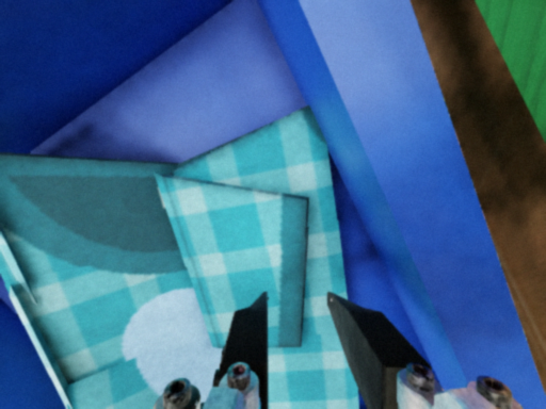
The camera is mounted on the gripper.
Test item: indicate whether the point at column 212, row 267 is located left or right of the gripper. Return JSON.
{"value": "left"}
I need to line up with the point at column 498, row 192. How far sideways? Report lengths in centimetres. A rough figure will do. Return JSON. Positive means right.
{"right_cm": 11}
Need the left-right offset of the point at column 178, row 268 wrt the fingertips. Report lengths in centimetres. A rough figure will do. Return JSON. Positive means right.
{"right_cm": -7}
